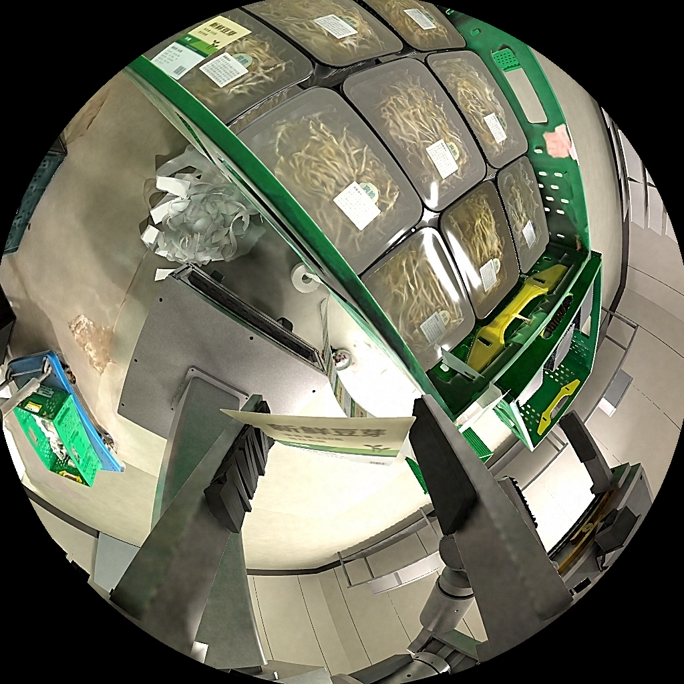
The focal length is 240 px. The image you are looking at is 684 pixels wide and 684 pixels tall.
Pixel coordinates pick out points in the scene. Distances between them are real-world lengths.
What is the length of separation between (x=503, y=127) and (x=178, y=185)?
3.086 feet

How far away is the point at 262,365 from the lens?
60.1 centimetres

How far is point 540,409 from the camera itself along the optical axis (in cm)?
69.0

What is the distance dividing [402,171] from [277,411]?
0.673m

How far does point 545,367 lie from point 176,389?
3.177 feet

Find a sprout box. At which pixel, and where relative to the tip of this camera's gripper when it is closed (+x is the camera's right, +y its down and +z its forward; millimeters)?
(483, 113), offset (183, -325, 82)

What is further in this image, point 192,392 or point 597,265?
point 192,392

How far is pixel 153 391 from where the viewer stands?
53.3cm

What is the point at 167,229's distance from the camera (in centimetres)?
60.6

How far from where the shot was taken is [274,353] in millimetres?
595

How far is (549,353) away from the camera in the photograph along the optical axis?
318 mm

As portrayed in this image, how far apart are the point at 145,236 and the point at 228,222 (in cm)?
37.3

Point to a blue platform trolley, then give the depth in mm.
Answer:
(96, 437), 773 mm

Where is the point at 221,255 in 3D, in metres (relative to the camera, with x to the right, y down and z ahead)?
(-0.453, -0.325, 0.790)

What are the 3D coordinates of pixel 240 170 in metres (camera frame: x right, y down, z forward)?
(-0.056, -0.094, 0.101)

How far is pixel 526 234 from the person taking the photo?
0.278 meters

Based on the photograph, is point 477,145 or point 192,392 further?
point 192,392

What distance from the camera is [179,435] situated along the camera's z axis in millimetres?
376
